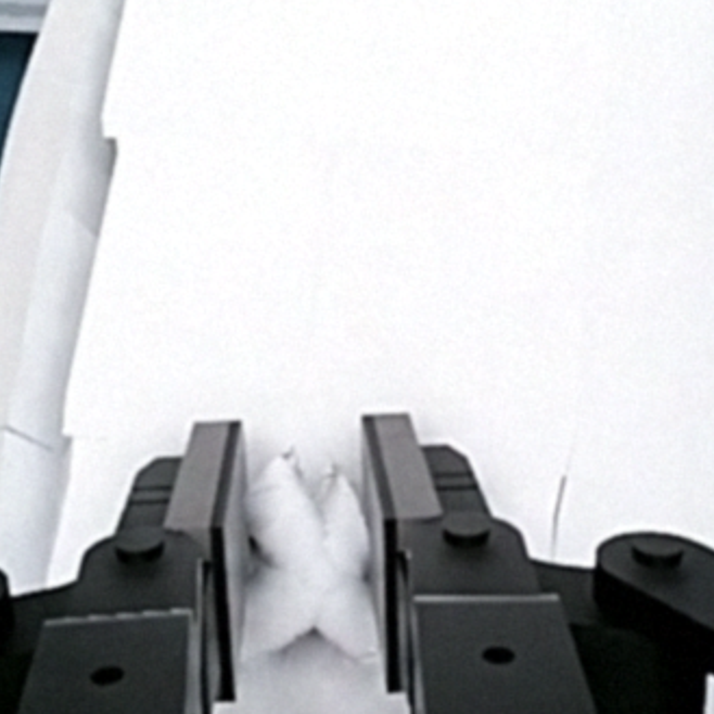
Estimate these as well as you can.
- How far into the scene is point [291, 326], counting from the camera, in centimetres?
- 17 cm
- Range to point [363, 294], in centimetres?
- 16 cm
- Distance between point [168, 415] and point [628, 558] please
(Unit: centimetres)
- 7 cm
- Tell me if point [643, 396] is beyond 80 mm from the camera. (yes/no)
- yes
